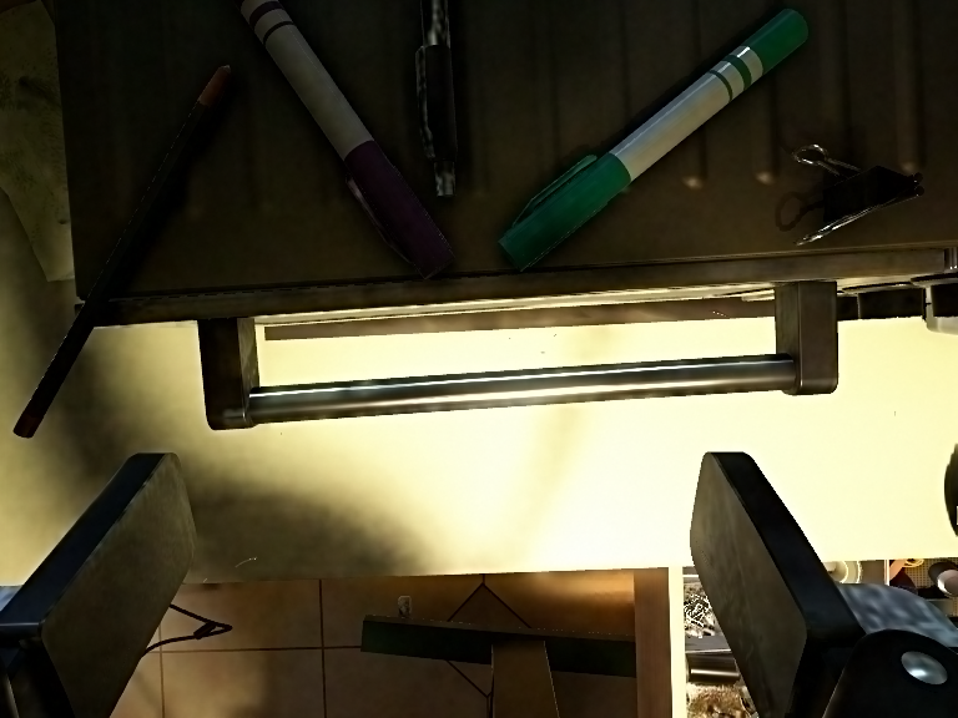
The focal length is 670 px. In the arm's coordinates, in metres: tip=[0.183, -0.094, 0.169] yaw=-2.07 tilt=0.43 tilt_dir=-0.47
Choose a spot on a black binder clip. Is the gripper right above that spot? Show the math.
Black binder clip: at (877, 196)
Spot straight below the gripper: (470, 391)
Gap right in the image ≈ 0.140 m
Gap up in the image ≈ 0.071 m
Image right, in the arm's axes = (cos(yaw), sin(yaw)) = (cos(-2.07), sin(-2.07)) = (-0.479, -0.878)
Image up, in the arm's axes = (-sin(yaw), cos(yaw)) = (0.878, -0.479)
Move = gap right * image right + gap up * image up = 0.140 * (-0.479, -0.878) + 0.071 * (0.878, -0.479) = (-0.005, -0.157) m
Goal = tip + move = (0.183, -0.094) + (-0.005, -0.157) = (0.178, -0.251) m
Length of the move = sqrt((-0.005)^2 + (-0.157)^2) = 0.157 m
Lined up (within 0.02 m)? 0.157 >= 0.02, so no
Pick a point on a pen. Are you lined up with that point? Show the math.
Pen: at (430, 86)
Spot straight below the gripper: (470, 391)
Gap right in the image ≈ -0.015 m
Gap up in the image ≈ 0.117 m
Image right, in the arm's axes = (cos(yaw), sin(yaw)) = (cos(-2.07), sin(-2.07)) = (-0.479, -0.878)
Image up, in the arm's axes = (-sin(yaw), cos(yaw)) = (0.878, -0.479)
Move = gap right * image right + gap up * image up = -0.015 * (-0.479, -0.878) + 0.117 * (0.878, -0.479) = (0.110, -0.043) m
Goal = tip + move = (0.183, -0.094) + (0.110, -0.043) = (0.293, -0.137) m
Length of the move = sqrt(0.110^2 + (-0.043)^2) = 0.118 m
Lined up (within 0.02 m)? 0.118 >= 0.02, so no
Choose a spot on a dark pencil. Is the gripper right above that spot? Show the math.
Dark pencil: at (208, 105)
Spot straight below the gripper: (470, 391)
Gap right in the image ≈ -0.099 m
Gap up in the image ≈ 0.111 m
Image right, in the arm's axes = (cos(yaw), sin(yaw)) = (cos(-2.07), sin(-2.07)) = (-0.479, -0.878)
Image up, in the arm's axes = (-sin(yaw), cos(yaw)) = (0.878, -0.479)
Move = gap right * image right + gap up * image up = -0.099 * (-0.479, -0.878) + 0.111 * (0.878, -0.479) = (0.145, 0.034) m
Goal = tip + move = (0.183, -0.094) + (0.145, 0.034) = (0.328, -0.060) m
Length of the move = sqrt(0.145^2 + 0.034^2) = 0.149 m
Lined up (within 0.02 m)? 0.149 >= 0.02, so no
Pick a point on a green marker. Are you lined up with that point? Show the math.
Green marker: at (554, 213)
Spot straight below the gripper: (470, 391)
Gap right in the image ≈ 0.032 m
Gap up in the image ≈ 0.069 m
Image right, in the arm's axes = (cos(yaw), sin(yaw)) = (cos(-2.07), sin(-2.07)) = (-0.479, -0.878)
Image up, in the arm's axes = (-sin(yaw), cos(yaw)) = (0.878, -0.479)
Move = gap right * image right + gap up * image up = 0.032 * (-0.479, -0.878) + 0.069 * (0.878, -0.479) = (0.045, -0.061) m
Goal = tip + move = (0.183, -0.094) + (0.045, -0.061) = (0.228, -0.155) m
Length of the move = sqrt(0.045^2 + (-0.061)^2) = 0.076 m
Lined up (within 0.02 m)? 0.076 >= 0.02, so no
